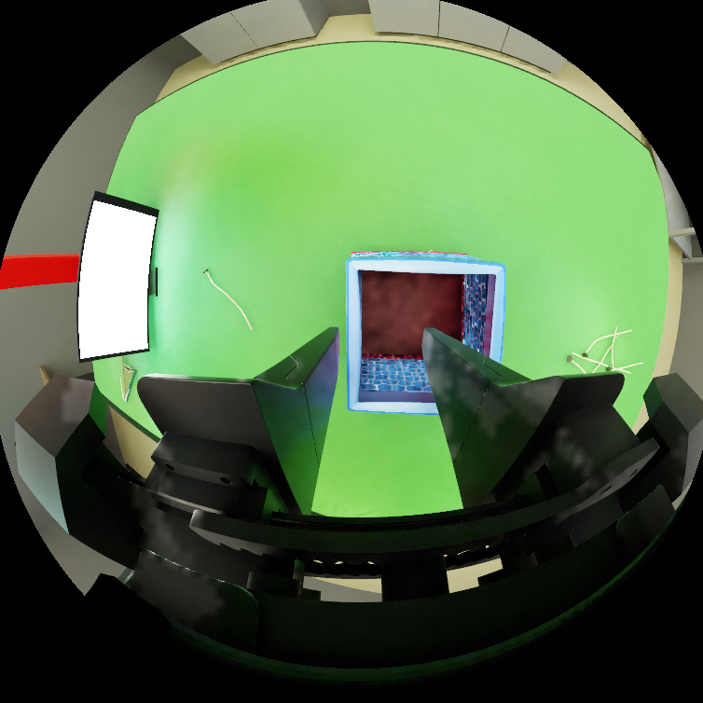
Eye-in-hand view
Q: The point at [536, 223] and the point at [295, 144]: which one is nearer to the camera?
A: The point at [536, 223].
Q: distance the flat rectangular panel near [109, 255] and the point at [507, 481]
In cm, please. A rough figure will do. Spell it out.
A: Fifty centimetres.
Q: Less than 13 centimetres from the camera: is that where the point at [241, 245] is?
A: No.
Q: Tell me the distance from the camera to the point at [444, 238]. In cm, please. A rough figure will do. Spell it out.
A: Twenty-five centimetres.
